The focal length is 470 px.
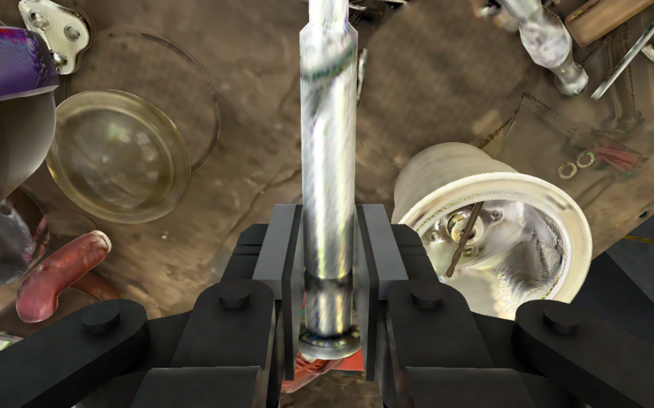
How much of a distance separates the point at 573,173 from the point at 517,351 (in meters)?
0.34

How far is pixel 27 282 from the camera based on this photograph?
12.64 inches

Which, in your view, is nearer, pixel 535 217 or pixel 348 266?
pixel 348 266

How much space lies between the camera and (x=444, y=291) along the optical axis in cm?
7.4

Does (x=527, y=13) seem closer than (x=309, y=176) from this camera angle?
No

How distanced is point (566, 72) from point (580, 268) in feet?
0.43

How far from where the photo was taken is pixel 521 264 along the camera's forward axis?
0.32 metres

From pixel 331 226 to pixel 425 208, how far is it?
166 mm

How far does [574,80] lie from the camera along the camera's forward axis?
1.034 feet

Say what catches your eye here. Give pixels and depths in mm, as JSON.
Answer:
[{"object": "steel pin", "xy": [326, 34], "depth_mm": 91}, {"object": "long thin metal rod", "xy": [606, 83], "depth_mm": 300}, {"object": "clear lid", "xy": [98, 170], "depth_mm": 341}]

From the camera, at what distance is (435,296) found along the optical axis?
70 mm

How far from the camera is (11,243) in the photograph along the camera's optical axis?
1.219ft

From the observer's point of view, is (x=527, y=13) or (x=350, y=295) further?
(x=527, y=13)

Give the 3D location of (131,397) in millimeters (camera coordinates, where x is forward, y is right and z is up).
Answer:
(66, -28, -27)

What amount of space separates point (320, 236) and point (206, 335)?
45 mm

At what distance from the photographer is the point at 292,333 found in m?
0.08

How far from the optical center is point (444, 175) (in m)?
0.29

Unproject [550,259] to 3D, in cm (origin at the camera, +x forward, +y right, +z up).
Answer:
(29.2, 14.0, -3.5)
